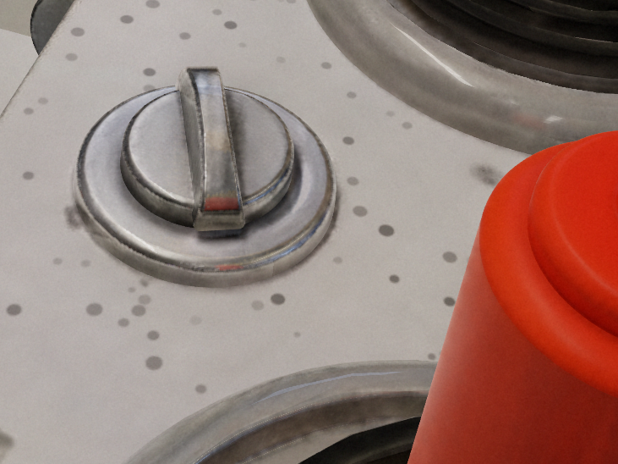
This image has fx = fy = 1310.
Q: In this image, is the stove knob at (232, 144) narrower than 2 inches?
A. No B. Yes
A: B
